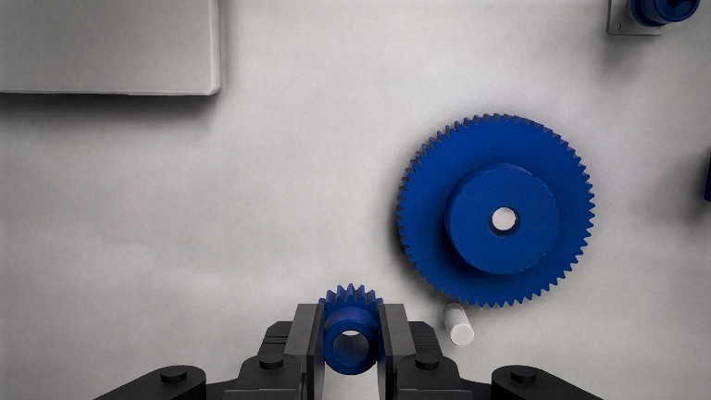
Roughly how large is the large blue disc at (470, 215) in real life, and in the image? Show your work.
True span: about 6.2 cm
Edge pixels: (400, 235), (591, 183)
Apparent span = sqrt((591 - 400)^2 + (235 - 183)^2) = 198 px
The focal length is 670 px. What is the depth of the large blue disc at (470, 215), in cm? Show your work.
Distance = focal length * true span / apparent span = 670 * 6.2 / 198 = 21.0 cm
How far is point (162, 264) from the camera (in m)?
0.227
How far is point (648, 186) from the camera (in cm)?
22.2
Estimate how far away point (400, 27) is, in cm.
21.1
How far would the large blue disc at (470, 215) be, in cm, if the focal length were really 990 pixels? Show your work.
Distance = focal length * true span / apparent span = 990 * 6.2 / 198 = 31.0 cm
